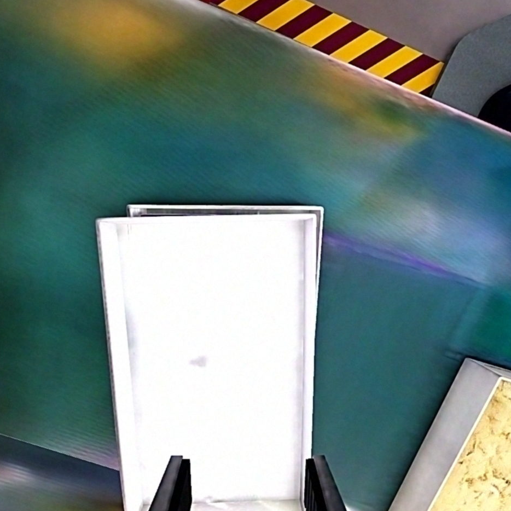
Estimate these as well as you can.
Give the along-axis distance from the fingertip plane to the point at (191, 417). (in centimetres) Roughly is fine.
8
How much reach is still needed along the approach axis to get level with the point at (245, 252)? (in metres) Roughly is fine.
0.08
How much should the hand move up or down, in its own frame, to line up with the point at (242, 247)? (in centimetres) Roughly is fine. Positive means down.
-8
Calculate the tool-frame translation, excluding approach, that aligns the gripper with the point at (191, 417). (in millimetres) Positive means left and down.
(+39, +34)
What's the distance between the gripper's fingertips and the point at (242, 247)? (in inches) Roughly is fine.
5
